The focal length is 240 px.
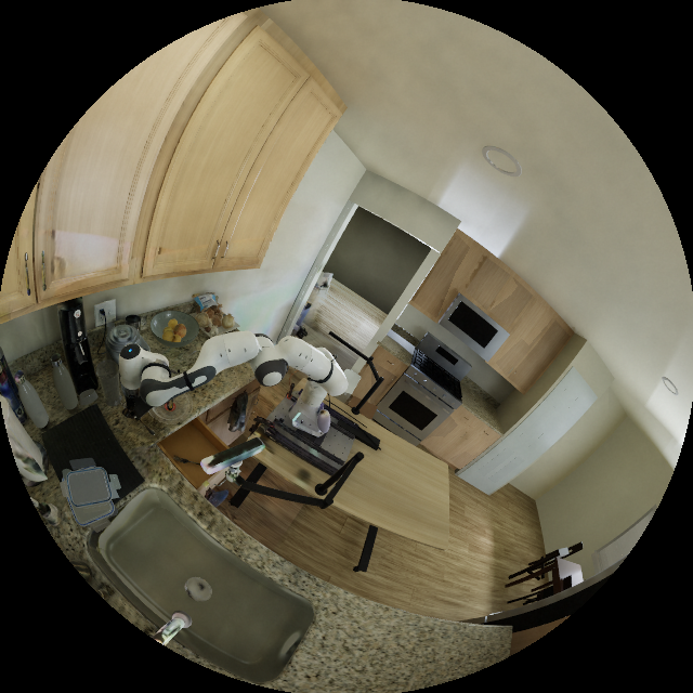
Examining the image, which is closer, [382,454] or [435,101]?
[435,101]

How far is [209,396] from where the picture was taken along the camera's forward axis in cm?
100.7

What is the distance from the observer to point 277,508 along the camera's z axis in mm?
1506

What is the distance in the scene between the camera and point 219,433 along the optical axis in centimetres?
133.3

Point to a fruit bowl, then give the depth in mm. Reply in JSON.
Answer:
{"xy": [191, 330], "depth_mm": 1203}

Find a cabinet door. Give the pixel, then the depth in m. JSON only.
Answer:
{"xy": [246, 219], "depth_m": 0.915}

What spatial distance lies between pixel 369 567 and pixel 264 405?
5.938 ft

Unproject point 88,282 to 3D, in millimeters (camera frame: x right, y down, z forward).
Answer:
(-783, -195, 409)

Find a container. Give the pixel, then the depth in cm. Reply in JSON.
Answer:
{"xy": [105, 476], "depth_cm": 42.8}

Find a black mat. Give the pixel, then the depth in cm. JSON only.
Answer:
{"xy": [92, 442], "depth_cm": 47.6}

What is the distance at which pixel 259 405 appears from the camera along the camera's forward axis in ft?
7.366

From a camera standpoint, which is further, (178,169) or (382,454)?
(382,454)

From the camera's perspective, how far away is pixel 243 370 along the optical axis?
1.264 meters

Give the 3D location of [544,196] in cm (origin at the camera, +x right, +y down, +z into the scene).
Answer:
(80.4, -61.0, 61.1)

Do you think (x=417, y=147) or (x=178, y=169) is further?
(x=417, y=147)

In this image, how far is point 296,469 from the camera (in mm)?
999

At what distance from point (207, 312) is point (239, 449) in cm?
117.0

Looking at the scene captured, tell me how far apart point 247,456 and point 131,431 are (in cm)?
61.6

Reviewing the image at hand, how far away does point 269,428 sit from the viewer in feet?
3.526

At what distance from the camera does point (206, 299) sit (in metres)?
1.344

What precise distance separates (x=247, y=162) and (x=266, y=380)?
2.701 ft
